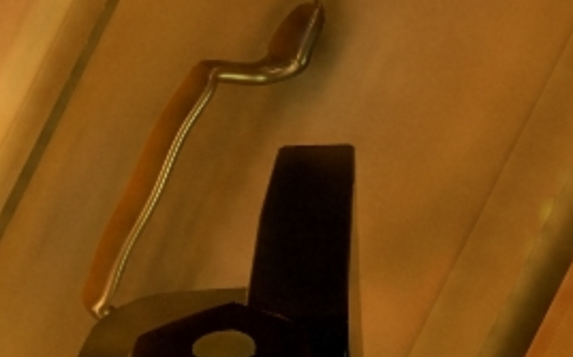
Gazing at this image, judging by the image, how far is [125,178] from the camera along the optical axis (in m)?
0.35

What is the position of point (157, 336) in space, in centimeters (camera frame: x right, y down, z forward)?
(-0.8, 1.0, 7.4)

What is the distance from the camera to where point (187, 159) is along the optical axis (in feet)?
1.08

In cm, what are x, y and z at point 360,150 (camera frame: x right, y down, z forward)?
(1.7, -0.6, 26.5)

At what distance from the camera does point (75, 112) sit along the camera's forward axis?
0.40 meters

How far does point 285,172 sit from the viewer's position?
10.6cm

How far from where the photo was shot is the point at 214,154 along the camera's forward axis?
1.039ft

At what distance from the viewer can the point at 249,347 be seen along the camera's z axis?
72 millimetres

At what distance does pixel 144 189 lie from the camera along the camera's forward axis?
0.28 m

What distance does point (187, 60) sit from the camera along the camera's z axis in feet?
1.15

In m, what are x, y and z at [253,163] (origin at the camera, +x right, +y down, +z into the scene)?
(-0.008, -0.004, 0.300)

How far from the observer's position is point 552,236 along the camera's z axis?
0.730 feet
